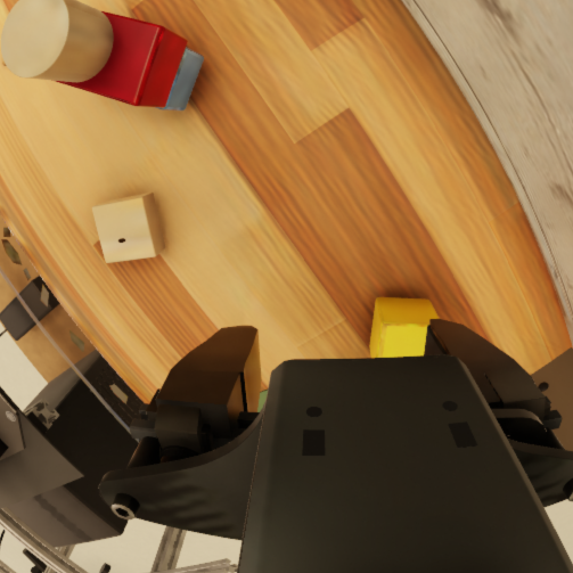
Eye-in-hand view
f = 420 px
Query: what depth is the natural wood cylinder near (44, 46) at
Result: 93 mm
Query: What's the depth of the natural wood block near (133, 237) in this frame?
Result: 191 mm
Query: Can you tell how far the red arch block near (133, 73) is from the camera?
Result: 122 mm
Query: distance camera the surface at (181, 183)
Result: 194 mm
